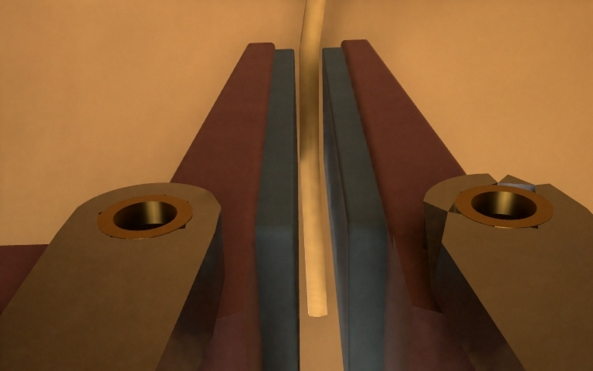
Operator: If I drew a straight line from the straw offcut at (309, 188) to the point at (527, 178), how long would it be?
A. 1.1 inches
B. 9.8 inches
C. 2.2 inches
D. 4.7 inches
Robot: C
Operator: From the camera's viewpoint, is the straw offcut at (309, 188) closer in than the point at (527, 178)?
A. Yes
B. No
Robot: A
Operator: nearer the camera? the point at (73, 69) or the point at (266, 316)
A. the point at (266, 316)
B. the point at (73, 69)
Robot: A
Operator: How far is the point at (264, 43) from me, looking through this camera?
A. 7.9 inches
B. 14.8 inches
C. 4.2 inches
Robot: C
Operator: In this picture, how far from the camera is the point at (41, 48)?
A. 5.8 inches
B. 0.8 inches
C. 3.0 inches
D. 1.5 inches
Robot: A
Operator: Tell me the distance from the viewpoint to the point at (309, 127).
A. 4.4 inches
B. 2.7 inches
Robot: A
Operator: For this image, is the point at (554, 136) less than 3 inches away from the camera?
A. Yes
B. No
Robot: B
